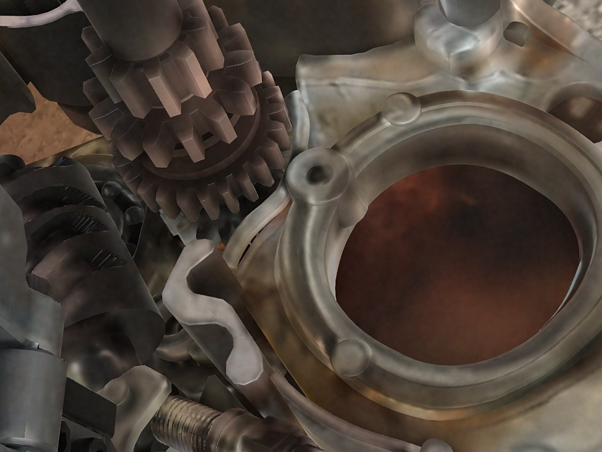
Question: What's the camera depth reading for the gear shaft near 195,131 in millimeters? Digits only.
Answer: 190

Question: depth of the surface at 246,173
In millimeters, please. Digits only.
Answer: 206

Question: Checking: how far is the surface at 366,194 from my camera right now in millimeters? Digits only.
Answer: 218

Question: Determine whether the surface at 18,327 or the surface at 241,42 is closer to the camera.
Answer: surface at 18,327

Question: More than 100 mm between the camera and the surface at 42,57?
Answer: Yes

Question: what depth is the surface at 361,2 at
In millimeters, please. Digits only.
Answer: 217

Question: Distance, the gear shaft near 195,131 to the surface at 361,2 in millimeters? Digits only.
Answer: 57

